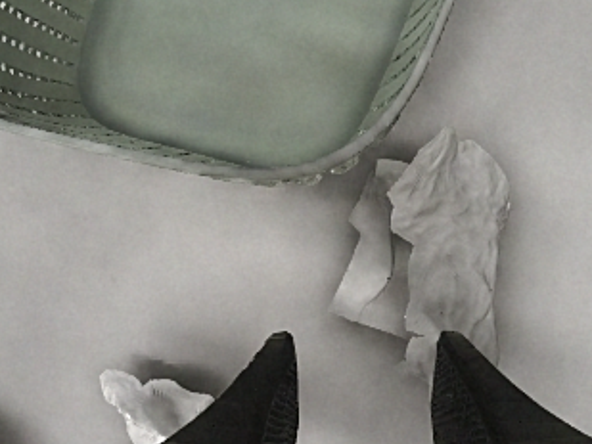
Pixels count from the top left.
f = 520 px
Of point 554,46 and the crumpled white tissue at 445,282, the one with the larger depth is point 554,46.
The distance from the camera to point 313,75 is 20.2 cm.
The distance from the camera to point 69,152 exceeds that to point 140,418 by 4.7 cm.
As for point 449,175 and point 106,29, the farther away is point 106,29.
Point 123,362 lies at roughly 20.3 cm from the camera.
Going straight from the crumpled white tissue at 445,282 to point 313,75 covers 9.5 cm.
